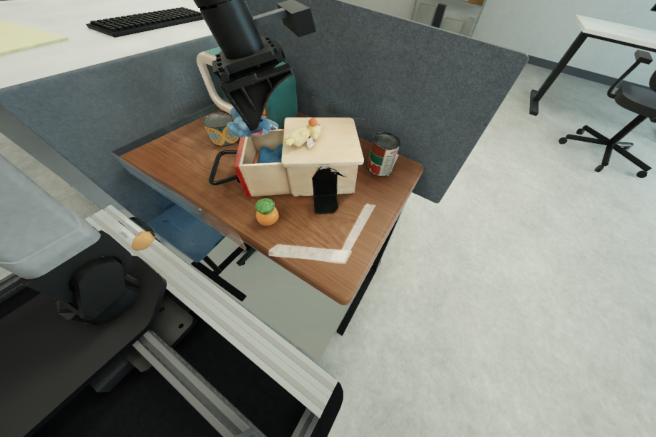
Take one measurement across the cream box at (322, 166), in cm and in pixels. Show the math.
Real span ~ 20.8 cm
Edge pixels: (322, 117), (322, 214)
Span in the image = 214 - 117 = 97 px
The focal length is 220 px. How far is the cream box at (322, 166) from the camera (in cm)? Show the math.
Distance = focal length * real span / span in the image = 220 * 20.8 / 97 = 47.2 cm
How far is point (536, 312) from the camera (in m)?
1.01
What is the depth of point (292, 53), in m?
0.55
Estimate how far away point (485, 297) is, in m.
1.03
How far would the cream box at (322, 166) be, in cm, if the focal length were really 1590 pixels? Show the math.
Distance = focal length * real span / span in the image = 1590 * 20.8 / 97 = 340.9 cm
